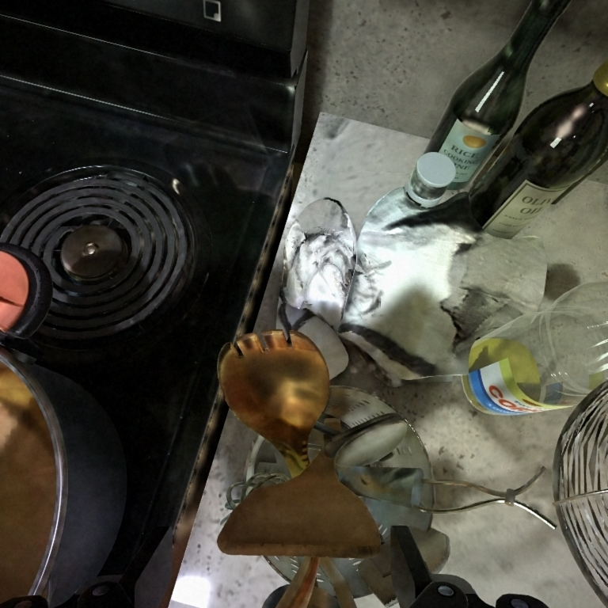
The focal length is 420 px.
Along the approach axis only, how far from the fingertips to the wooden slotted spoon at <268, 405>? -> The wooden slotted spoon at <268, 405> is 7.1cm ahead.
Looking at the image, how far left or right of the fingertips is the round grey cap at <434, 164>? -> Roughly 14.7cm right.
Advance the TCP 40cm along its approach direction: would it remain short of the dark oil bottle at <518, 192>? (Y/N) -> N.
How far is the rounded utensil at <359, 447> from the end of the gripper fingers? -> Close to 9.6cm.
The wire strainer at <558, 450>: still ahead of the fingertips after they advance 4.3cm in the direction they face? (Y/N) -> Y.
Quick check: fingertips to the flat wooden spatula at <272, 511>, along the approach axis, how far? -> 0.5cm ahead.
Give me the in-plane correction for aiming the gripper at the dark oil bottle at <518, 192>. -> Just 22.3cm right and 21.3cm up.
10cm forward along the gripper axis — would that still leave it short of the round grey cap at <434, 164>? (Y/N) -> Y.
